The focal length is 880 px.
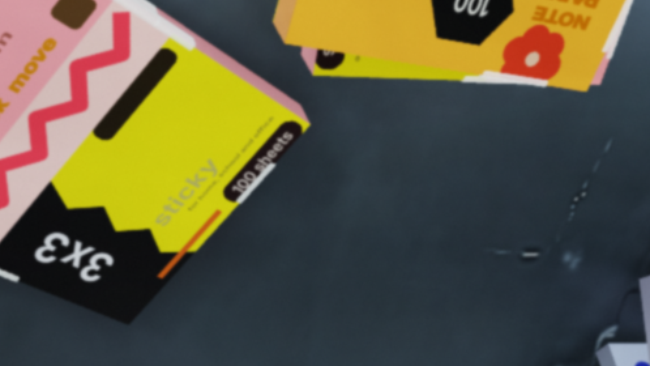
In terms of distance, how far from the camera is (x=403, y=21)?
0.184 meters

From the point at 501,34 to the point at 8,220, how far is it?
12.7cm

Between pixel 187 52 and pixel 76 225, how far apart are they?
5.5 cm

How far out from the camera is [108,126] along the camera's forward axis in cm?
21.4

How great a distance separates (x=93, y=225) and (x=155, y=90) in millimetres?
41

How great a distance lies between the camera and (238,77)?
0.707 feet

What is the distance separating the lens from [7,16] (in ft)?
0.631

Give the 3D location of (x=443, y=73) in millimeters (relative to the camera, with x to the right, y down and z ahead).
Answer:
(28, -26, 207)

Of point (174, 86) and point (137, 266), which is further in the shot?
point (137, 266)

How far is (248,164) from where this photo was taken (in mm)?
231

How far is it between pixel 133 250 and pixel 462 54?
10.3cm

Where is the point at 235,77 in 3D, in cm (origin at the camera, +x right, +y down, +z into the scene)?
(-2.2, -2.6, 21.5)

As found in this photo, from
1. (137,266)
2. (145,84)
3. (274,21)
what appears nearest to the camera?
(274,21)

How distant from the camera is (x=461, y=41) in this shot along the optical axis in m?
0.191

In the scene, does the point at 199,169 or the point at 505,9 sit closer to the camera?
the point at 505,9

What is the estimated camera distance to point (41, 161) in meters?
0.214

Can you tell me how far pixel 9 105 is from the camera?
8.02 inches

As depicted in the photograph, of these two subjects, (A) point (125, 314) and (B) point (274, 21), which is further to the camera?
(A) point (125, 314)

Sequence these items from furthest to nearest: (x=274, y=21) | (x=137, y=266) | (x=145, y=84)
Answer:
(x=137, y=266) → (x=145, y=84) → (x=274, y=21)

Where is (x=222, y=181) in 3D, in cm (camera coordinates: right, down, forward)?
(-2.7, -0.1, 23.2)

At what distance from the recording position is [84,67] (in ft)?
0.667

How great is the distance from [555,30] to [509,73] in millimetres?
14

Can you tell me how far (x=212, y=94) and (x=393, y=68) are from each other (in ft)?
0.150
